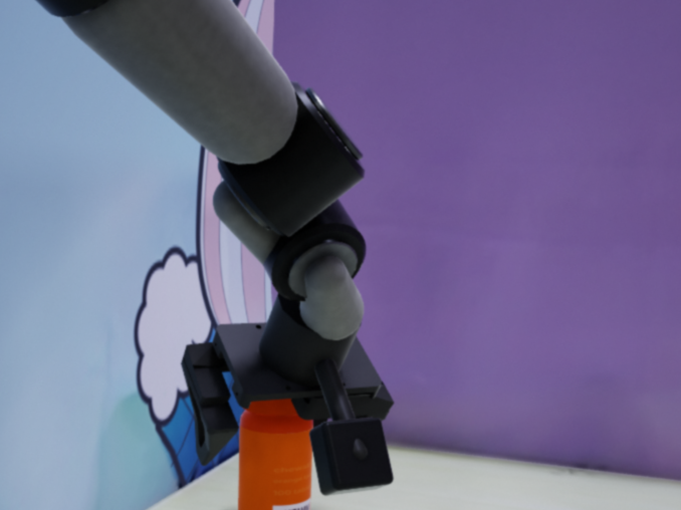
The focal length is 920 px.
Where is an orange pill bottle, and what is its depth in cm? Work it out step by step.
Pixel: (263, 462)
Edges: (239, 471), (311, 473)
Apparent span = √((311 − 239)² + (473 − 471)²) = 72 px
Real span ≈ 5.2 cm
Depth = focal length × real span / apparent span = 920 × 5.2 / 72 = 66.4 cm
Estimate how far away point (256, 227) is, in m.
0.495
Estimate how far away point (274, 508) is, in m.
0.648
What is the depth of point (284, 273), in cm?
51.3
